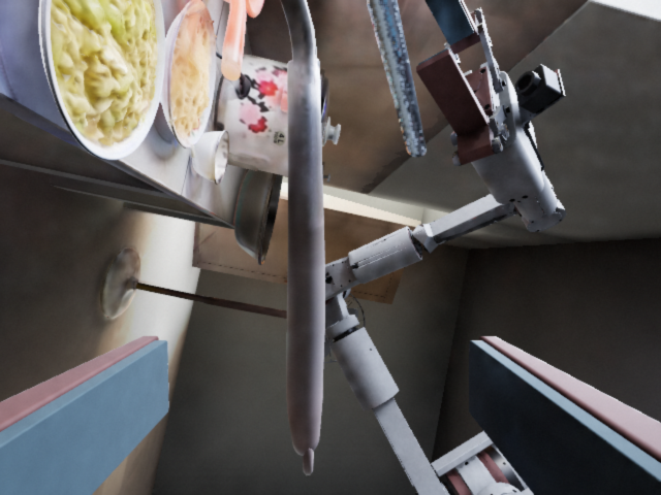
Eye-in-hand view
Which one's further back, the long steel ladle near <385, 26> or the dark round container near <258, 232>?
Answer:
dark round container
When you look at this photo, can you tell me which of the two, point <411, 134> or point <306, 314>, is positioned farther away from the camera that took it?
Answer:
point <411, 134>
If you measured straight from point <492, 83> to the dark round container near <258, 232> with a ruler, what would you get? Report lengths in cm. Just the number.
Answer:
92.5
